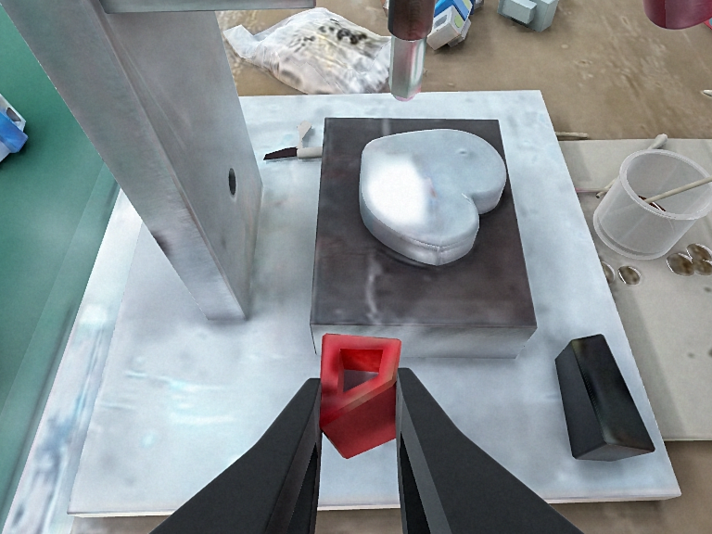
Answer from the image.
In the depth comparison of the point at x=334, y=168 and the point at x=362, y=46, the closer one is the point at x=334, y=168.
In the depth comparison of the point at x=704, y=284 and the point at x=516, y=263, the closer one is the point at x=516, y=263.
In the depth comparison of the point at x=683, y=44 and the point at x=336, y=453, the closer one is the point at x=336, y=453.
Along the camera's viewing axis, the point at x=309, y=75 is 28.1 cm out.
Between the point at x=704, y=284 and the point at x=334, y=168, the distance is 16.9 cm.
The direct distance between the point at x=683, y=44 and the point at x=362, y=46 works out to 21.2 cm.
